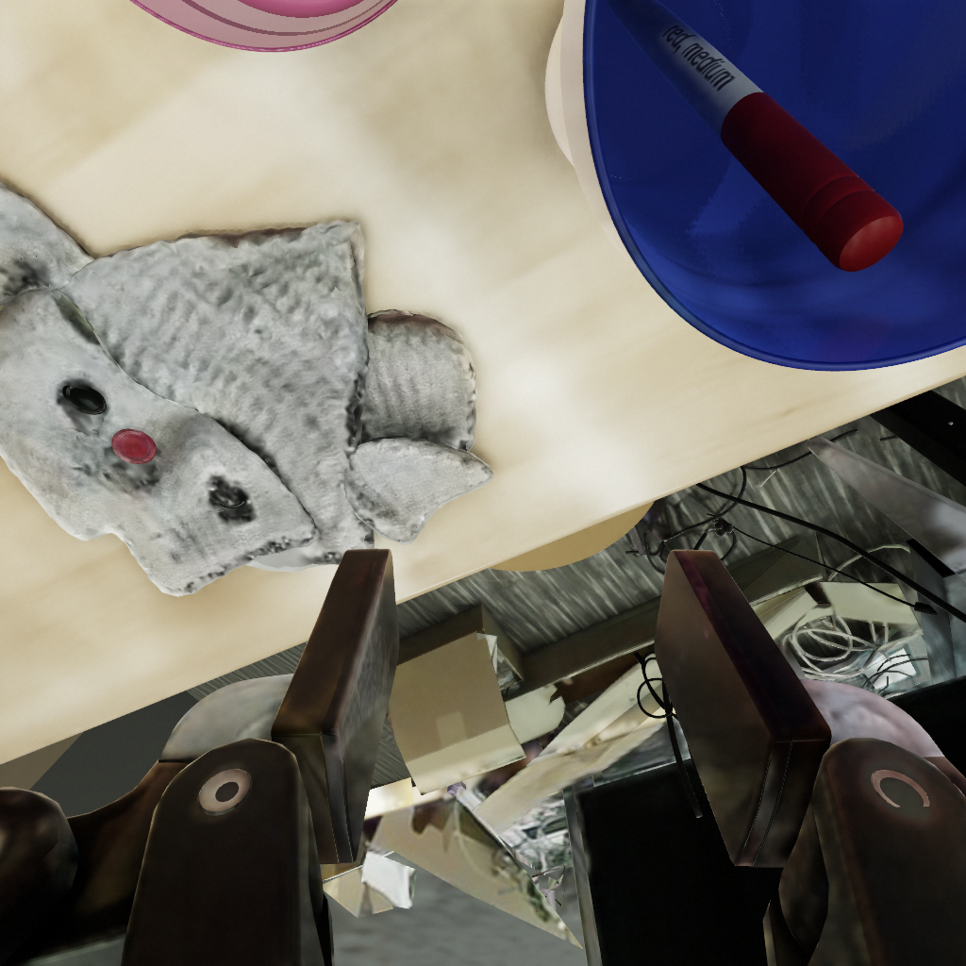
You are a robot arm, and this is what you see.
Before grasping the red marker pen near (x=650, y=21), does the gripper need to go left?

No

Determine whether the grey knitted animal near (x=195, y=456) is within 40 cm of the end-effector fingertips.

Yes

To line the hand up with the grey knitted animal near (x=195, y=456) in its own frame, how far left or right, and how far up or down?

13.4 cm to the left, 4.2 cm down

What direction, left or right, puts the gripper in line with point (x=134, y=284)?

Left

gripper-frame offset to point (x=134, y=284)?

14.0 cm to the left, 3.1 cm up, 15.2 cm forward

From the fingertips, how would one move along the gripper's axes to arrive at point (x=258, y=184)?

8.8 cm to the left, 6.5 cm up, 15.5 cm forward

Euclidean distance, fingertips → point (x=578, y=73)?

7.5 cm

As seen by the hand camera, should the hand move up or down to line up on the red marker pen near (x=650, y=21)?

Up

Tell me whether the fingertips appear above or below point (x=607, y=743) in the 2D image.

Above

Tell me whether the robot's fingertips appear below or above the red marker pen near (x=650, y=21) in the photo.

Below

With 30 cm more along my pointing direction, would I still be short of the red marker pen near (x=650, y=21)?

No

